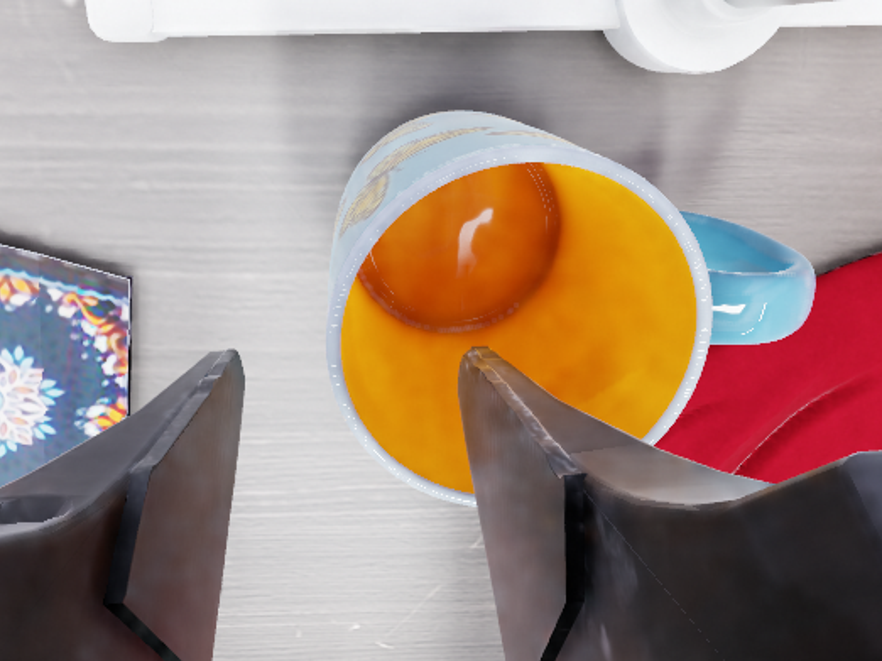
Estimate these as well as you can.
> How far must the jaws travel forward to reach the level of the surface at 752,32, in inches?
Looks like 4.3 in.
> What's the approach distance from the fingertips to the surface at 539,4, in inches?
4.7 in.
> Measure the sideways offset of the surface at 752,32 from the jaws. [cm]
12.5 cm to the right to line up with the surface at 752,32.
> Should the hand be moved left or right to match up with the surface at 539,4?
Going by the photo, right.
